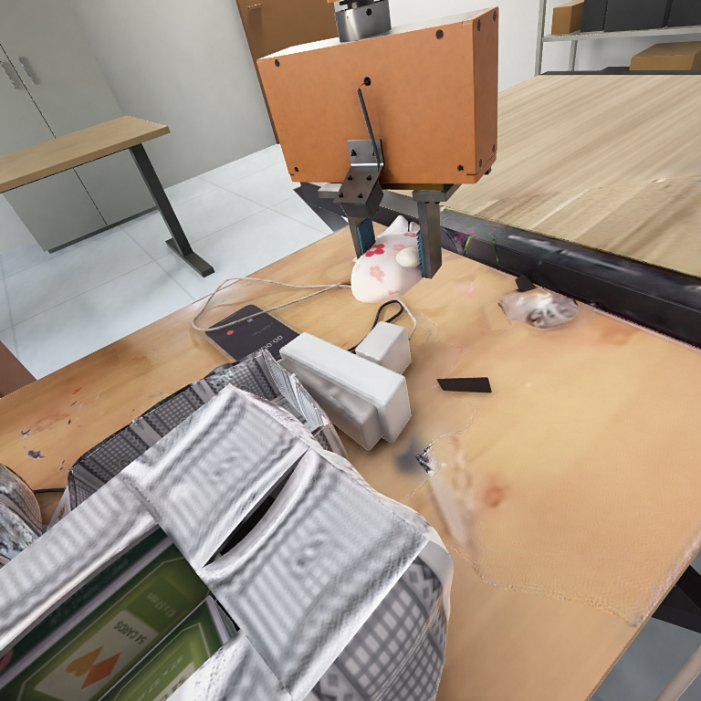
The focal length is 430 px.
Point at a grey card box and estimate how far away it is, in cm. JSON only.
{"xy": [379, 588], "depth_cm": 13.3}
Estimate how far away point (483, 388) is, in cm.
40.2
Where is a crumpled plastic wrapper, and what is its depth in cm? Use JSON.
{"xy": [544, 315], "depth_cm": 45.5}
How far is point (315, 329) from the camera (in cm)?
52.7
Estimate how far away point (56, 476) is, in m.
0.425
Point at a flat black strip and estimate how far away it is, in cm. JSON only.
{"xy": [465, 384], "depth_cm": 41.0}
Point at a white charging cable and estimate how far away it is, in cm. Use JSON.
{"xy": [308, 287], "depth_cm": 60.0}
